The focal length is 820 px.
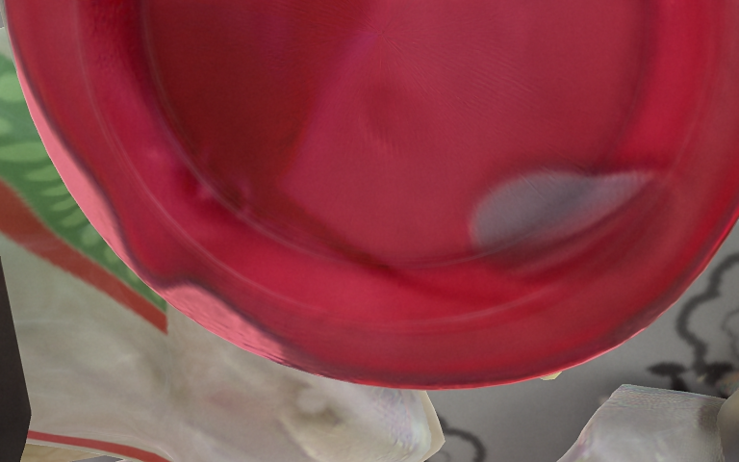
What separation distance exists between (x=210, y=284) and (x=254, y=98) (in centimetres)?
2.5

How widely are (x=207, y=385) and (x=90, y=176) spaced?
101mm

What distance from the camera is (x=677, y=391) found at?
1.227 feet

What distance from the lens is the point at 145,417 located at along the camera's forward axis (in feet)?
0.643

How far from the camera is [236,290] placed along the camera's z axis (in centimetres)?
10.5

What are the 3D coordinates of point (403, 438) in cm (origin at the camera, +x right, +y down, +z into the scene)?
(0.9, 5.4, 21.4)

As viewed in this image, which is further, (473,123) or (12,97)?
(12,97)

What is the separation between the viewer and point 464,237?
0.363 ft

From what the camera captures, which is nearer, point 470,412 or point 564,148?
point 564,148

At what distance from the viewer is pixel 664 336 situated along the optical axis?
36.4 cm

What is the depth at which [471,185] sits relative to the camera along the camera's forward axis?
0.107 m

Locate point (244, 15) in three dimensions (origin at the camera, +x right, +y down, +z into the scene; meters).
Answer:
(-0.016, -0.027, 0.104)

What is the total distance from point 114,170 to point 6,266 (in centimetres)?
10.3

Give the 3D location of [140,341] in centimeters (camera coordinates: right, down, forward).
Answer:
(-5.6, 2.7, 20.0)

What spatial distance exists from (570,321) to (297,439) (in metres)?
0.119

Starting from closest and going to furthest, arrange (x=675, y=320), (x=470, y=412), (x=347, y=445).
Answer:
1. (x=347, y=445)
2. (x=675, y=320)
3. (x=470, y=412)

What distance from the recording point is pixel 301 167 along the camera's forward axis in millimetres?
110

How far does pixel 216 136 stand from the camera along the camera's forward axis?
11.1 centimetres

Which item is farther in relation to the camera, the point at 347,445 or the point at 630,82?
the point at 347,445

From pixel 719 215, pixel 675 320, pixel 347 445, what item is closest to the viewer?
pixel 719 215

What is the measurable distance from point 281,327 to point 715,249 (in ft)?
0.178

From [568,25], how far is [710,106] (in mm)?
19

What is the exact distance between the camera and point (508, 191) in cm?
10.7
